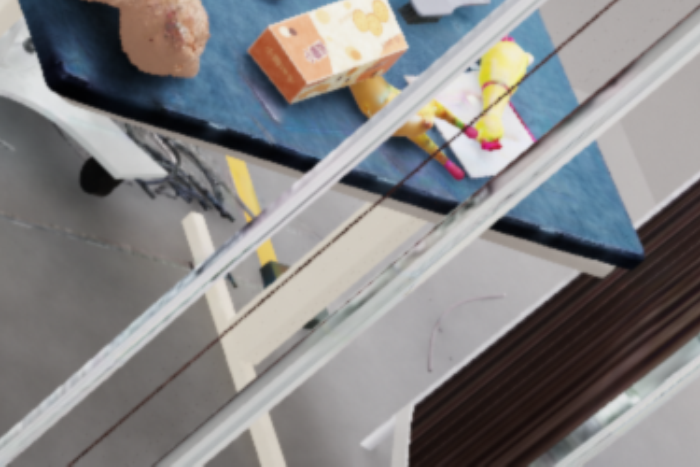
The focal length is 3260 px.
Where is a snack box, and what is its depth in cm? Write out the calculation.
Pixel: (351, 42)
Edges: (314, 9), (341, 87)
Size in pixels = sqrt((341 - 314)**2 + (87 - 9)**2) = 83 px
Physical size ~ 11.6 cm
Distance from the camera = focal length * physical size / size in pixels = 3260 * 11.6 / 83 = 455.6 cm
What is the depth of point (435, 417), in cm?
527.1
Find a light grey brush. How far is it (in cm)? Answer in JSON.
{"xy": [413, 8], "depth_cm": 483.9}
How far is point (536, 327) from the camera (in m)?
5.186
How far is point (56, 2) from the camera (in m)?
4.186
